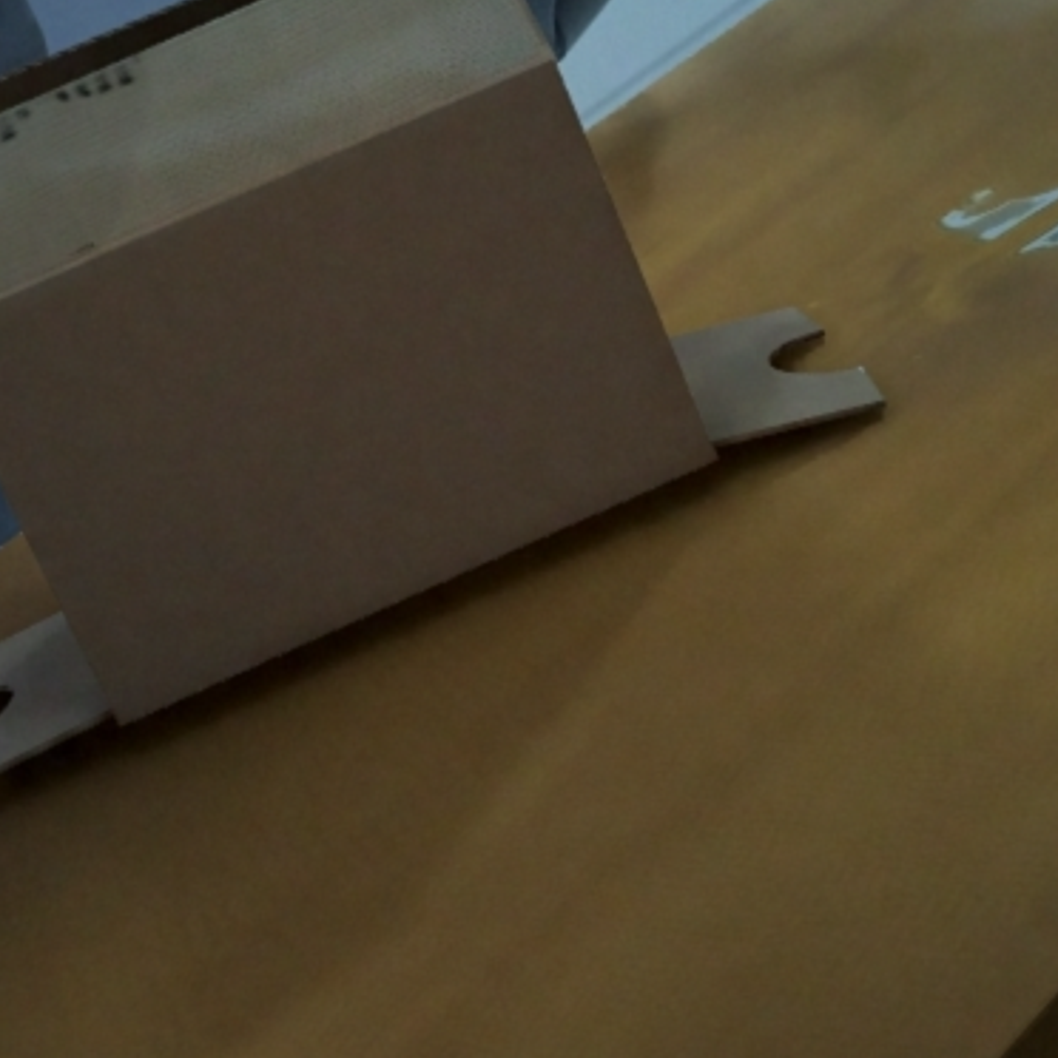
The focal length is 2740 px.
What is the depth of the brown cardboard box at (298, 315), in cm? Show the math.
Physical size ~ 20.2 cm
Edges: (169, 6), (415, 593)
Size in the image = sqrt((415 - 169)**2 + (593 - 6)**2) = 636 px
Depth = focal length * physical size / size in the image = 2740 * 20.2 / 636 = 87.0 cm
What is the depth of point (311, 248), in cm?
81.2
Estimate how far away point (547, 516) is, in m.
0.846
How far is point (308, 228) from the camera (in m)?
0.810
